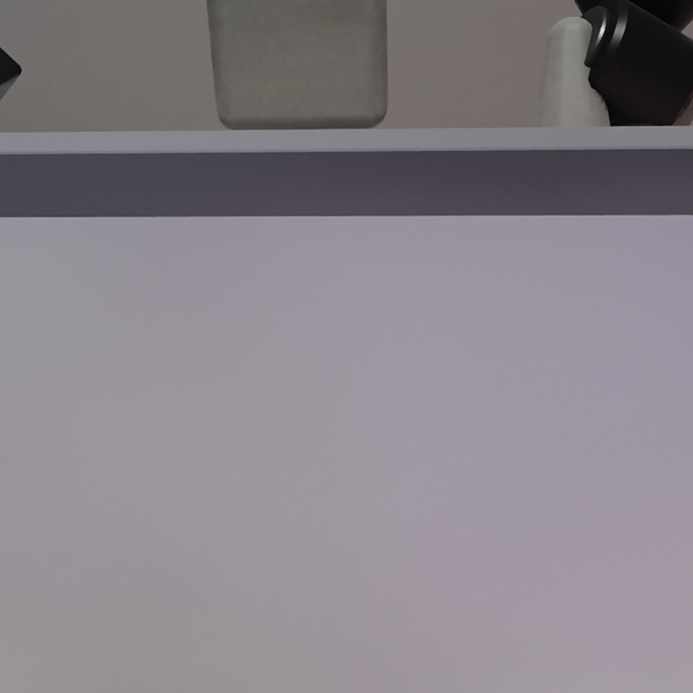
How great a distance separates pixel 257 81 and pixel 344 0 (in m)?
0.113

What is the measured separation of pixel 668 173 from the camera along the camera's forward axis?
1.297 ft

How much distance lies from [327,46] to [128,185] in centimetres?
64.3

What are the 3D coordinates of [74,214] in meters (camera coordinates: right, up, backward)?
(-0.106, 0.051, -0.420)

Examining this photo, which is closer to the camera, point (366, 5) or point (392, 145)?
point (392, 145)

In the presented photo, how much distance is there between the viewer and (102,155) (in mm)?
407

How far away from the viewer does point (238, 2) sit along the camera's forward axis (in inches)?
39.24

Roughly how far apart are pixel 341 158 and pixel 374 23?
0.646 metres

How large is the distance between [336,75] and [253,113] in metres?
0.089

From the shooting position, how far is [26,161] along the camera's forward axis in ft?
1.347

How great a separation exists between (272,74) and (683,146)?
2.269 feet

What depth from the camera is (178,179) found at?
410 mm

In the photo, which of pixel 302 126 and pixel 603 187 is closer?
pixel 603 187

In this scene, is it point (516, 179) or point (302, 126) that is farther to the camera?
point (302, 126)

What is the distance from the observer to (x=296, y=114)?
1046mm

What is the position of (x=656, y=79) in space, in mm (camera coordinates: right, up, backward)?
(145, 125, -504)

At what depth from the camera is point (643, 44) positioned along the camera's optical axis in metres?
0.500

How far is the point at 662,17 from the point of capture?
53.1cm

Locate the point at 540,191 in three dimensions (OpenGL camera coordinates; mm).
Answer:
(72, 58, -402)

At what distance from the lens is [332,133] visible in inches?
16.38

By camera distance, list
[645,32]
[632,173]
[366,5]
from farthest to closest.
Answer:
[366,5] > [645,32] > [632,173]

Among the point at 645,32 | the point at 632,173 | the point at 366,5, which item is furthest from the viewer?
the point at 366,5

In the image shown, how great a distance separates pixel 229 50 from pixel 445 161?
0.671m
